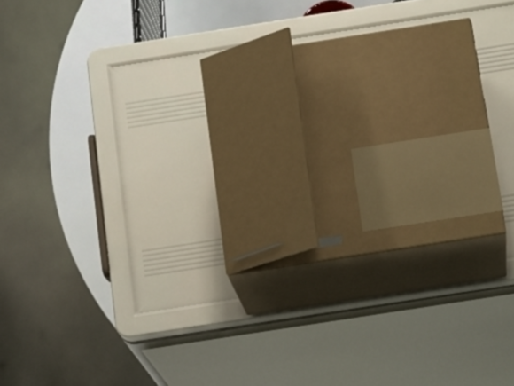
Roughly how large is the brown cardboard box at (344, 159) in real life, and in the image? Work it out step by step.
Actual size ≈ 25.3 cm
Edges: (214, 179), (490, 138)
Size in the image = √((490 - 214)² + (179 - 138)²) = 279 px
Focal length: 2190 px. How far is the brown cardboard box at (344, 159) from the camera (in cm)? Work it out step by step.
Distance from the camera = focal length · actual size / size in the image = 2190 · 25.3 / 279 = 198.6 cm
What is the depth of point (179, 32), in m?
3.09
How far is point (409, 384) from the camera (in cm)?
246.5
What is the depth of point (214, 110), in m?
2.01
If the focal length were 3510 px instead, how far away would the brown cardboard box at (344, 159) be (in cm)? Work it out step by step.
Distance from the camera = focal length · actual size / size in the image = 3510 · 25.3 / 279 = 318.3 cm
